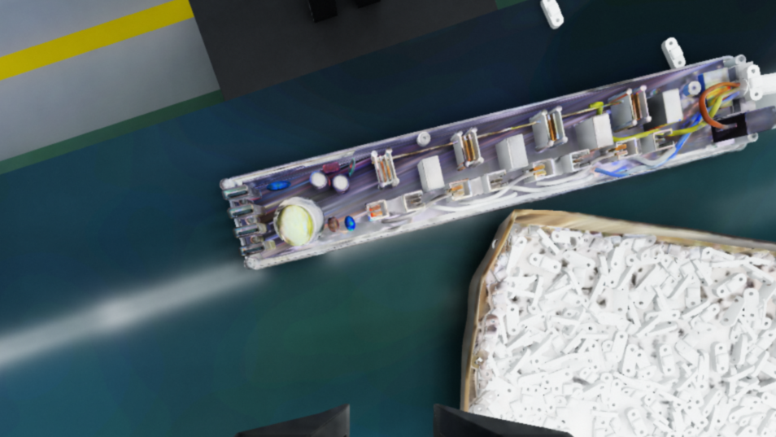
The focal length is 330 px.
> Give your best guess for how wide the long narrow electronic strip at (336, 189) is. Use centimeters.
I'd put it at 6.1 cm.
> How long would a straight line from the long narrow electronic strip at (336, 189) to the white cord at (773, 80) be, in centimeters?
That's roughly 27.3 cm.
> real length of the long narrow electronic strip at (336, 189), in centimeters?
It measures roughly 32.6 cm.
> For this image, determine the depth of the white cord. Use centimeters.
Somewhere near 20.0 cm.
